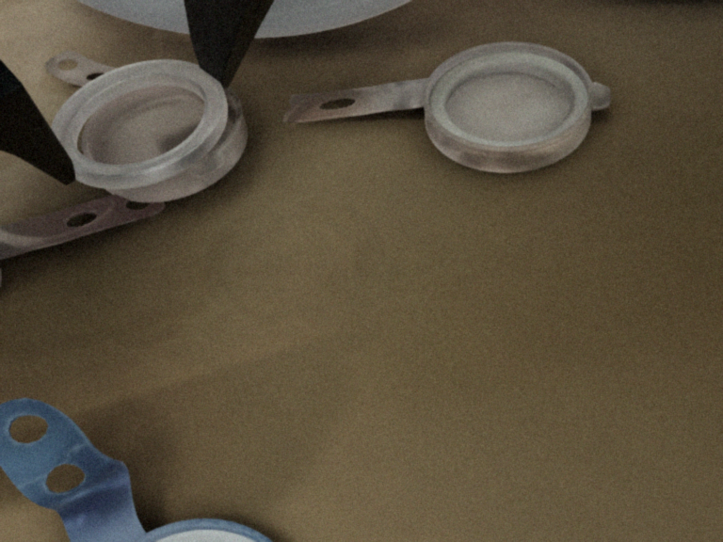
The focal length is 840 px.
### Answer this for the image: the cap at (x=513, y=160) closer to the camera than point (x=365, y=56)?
Yes.

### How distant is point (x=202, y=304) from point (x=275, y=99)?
0.103 m.

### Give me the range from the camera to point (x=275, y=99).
0.335 m.

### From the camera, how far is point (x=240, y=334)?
0.263 m.

